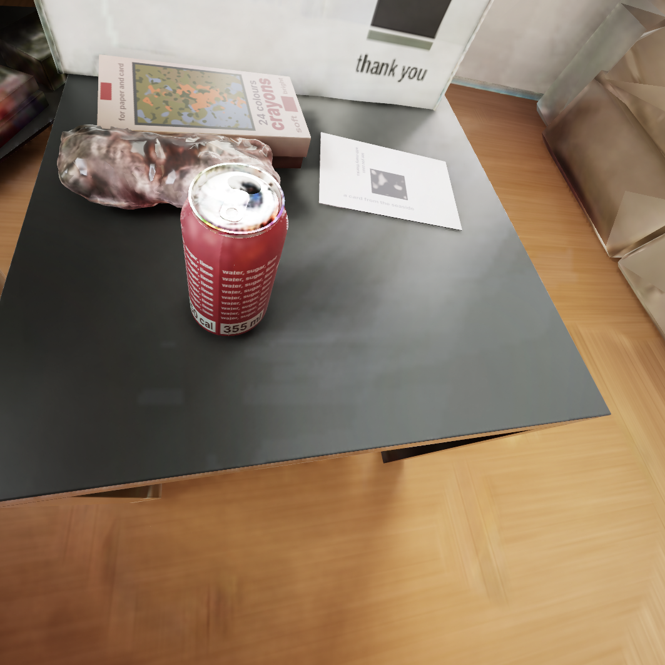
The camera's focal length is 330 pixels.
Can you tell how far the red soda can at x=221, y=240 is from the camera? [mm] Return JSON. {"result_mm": 177}
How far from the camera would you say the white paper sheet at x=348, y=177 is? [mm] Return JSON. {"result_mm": 405}
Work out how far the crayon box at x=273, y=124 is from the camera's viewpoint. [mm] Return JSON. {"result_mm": 342}
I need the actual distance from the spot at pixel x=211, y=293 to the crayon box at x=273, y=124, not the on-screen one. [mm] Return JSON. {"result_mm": 235}
